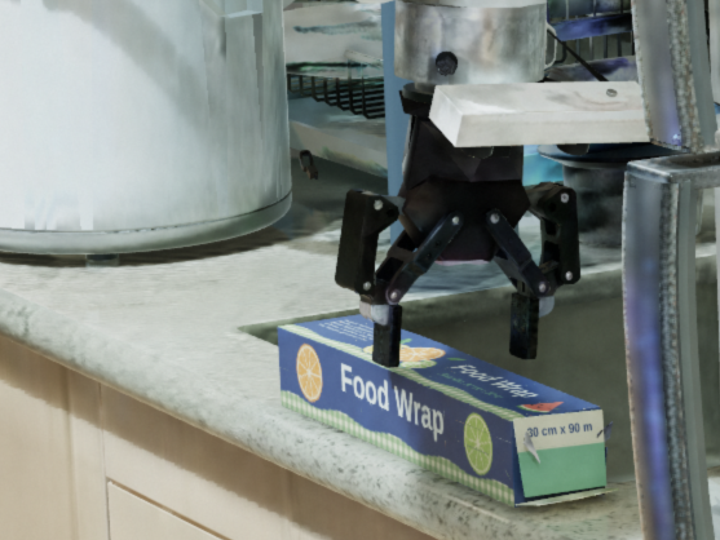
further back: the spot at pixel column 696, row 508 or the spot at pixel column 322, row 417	spot at pixel column 322, row 417
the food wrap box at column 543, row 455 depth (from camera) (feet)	8.7
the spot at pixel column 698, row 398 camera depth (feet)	6.6
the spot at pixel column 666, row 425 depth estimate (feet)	6.6
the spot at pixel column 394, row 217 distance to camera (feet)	9.0
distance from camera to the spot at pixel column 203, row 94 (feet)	11.0
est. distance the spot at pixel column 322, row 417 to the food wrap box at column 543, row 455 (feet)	0.8
